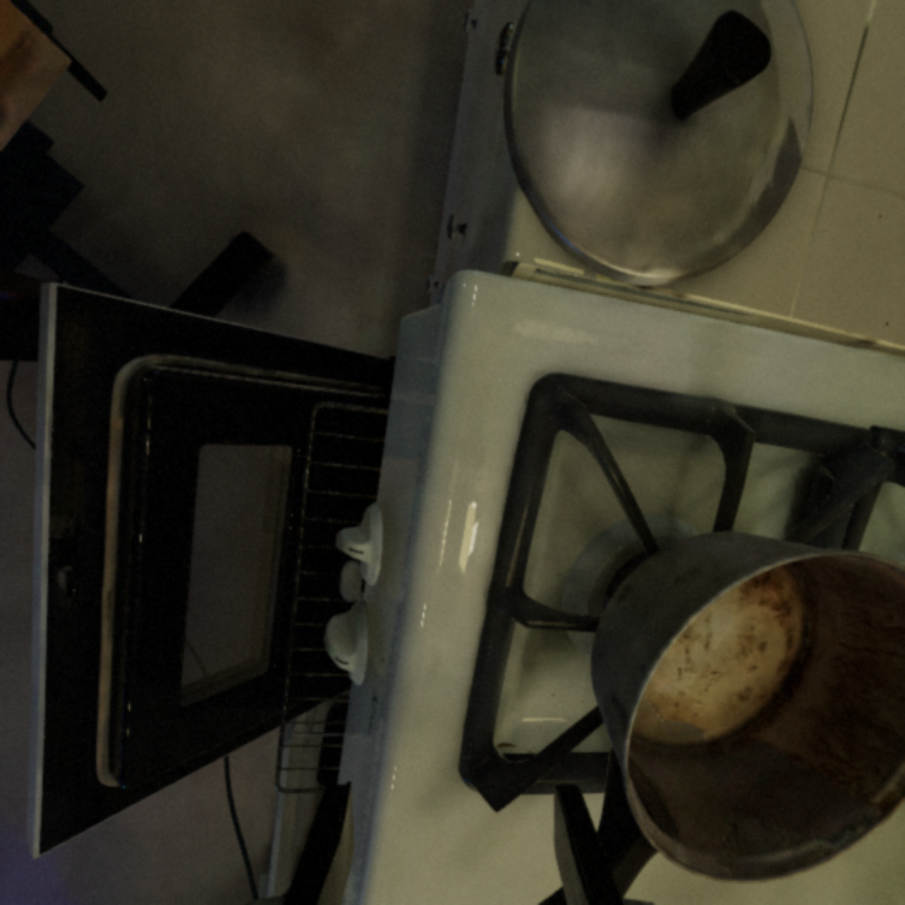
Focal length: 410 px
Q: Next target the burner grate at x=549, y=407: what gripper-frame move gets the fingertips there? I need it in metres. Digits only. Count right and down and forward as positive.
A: (+0.051, -0.114, +0.112)
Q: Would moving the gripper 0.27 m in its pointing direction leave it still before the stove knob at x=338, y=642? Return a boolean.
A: false
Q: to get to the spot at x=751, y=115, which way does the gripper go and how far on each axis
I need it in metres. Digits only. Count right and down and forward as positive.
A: (+0.140, -0.251, +0.097)
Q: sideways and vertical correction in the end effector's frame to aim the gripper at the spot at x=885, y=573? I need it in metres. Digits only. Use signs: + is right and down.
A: (+0.191, -0.040)
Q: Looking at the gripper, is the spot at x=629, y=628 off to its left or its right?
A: right
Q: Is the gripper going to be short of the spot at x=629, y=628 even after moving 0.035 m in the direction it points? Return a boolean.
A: true
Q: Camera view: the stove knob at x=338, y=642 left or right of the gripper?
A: left
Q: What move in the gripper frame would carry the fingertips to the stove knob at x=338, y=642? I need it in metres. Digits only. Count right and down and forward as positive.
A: (-0.081, +0.049, +0.168)
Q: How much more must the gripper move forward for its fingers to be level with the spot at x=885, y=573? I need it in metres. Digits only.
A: 0.067
